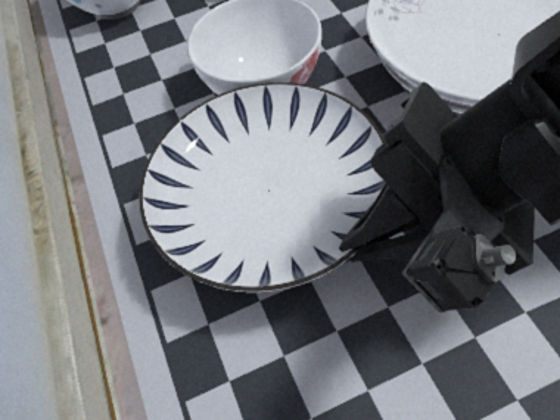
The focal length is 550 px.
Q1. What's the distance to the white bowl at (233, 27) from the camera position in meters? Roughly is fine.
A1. around 0.52m

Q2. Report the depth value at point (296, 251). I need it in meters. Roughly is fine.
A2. around 0.37m

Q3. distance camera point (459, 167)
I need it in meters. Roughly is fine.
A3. around 0.27m

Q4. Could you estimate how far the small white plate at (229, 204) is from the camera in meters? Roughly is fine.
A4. around 0.40m

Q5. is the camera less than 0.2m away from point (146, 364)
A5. no

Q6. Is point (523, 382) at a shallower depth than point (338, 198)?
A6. yes

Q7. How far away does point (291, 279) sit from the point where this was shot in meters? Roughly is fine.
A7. around 0.35m

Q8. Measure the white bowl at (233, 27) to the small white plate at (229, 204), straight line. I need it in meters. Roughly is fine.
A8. around 0.20m

